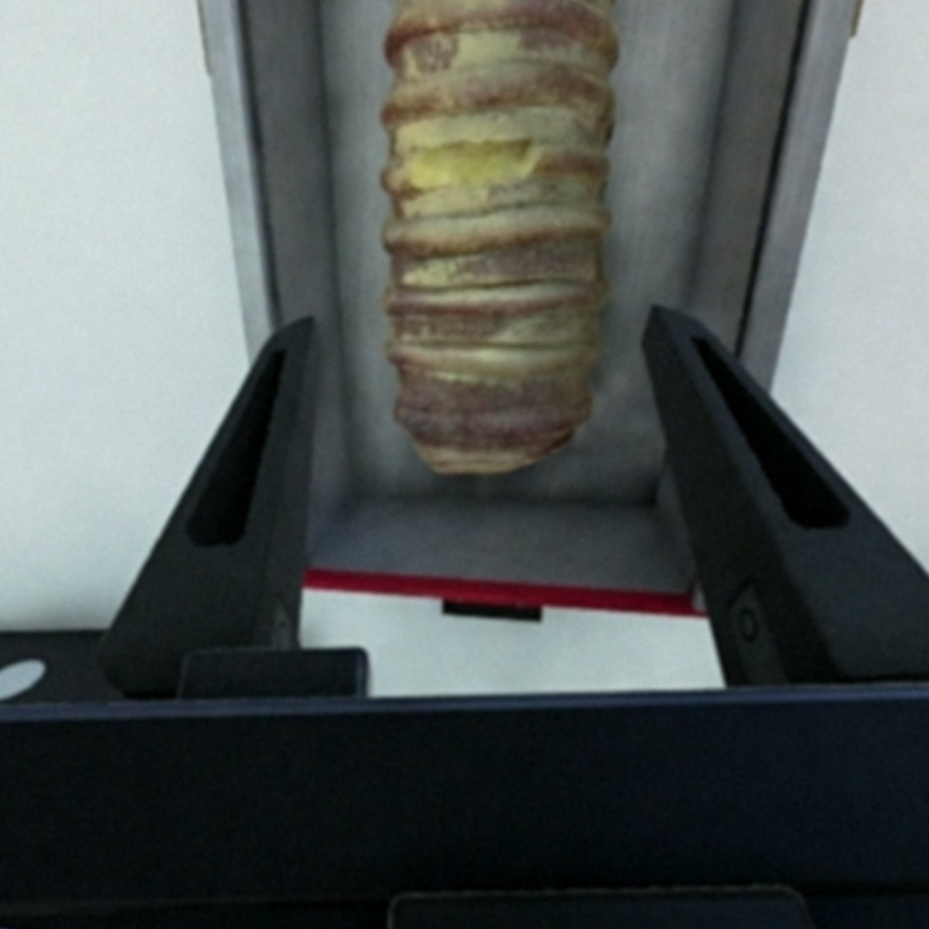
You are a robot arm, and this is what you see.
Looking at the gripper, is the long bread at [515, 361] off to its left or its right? Right
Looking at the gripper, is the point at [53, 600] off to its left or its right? Left
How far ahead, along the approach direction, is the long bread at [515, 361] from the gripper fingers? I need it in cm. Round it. 5 centimetres
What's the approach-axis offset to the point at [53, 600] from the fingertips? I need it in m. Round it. 0.06 metres
